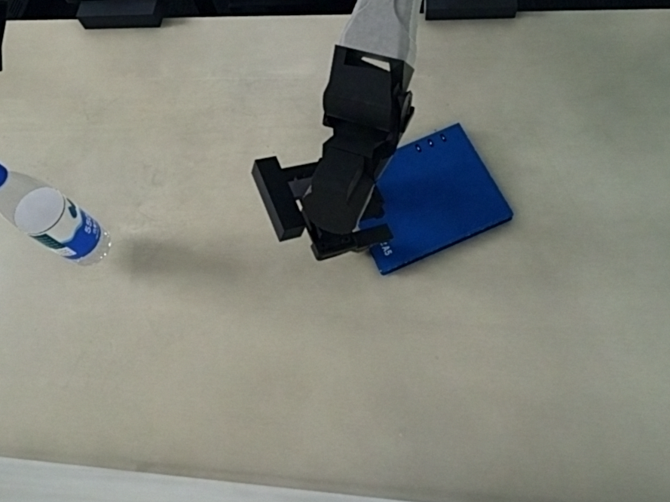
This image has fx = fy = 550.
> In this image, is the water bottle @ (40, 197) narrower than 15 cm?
yes
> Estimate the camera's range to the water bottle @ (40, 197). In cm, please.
62.9 cm
